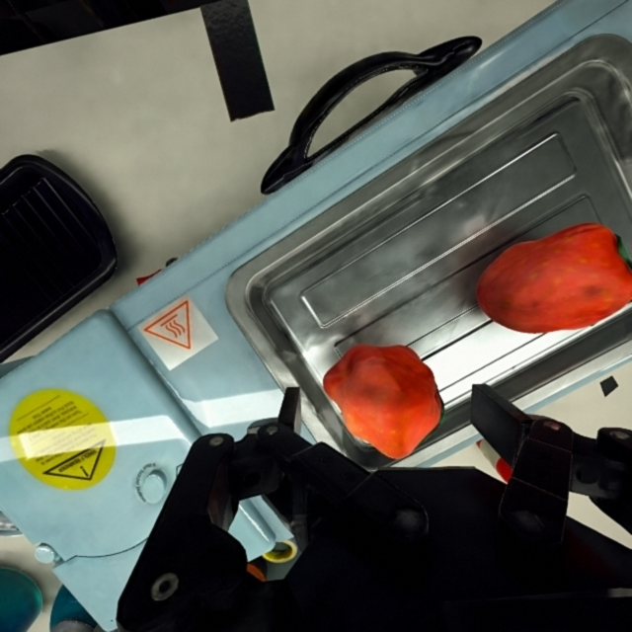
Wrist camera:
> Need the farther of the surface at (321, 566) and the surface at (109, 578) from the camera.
surface at (109, 578)
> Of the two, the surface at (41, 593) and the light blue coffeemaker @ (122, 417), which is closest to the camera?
light blue coffeemaker @ (122, 417)
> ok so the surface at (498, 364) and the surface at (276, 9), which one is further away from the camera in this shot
surface at (276, 9)
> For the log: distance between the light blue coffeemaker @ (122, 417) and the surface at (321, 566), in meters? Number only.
0.158
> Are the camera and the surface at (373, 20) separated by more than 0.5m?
No
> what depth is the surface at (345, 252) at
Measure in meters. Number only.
0.170
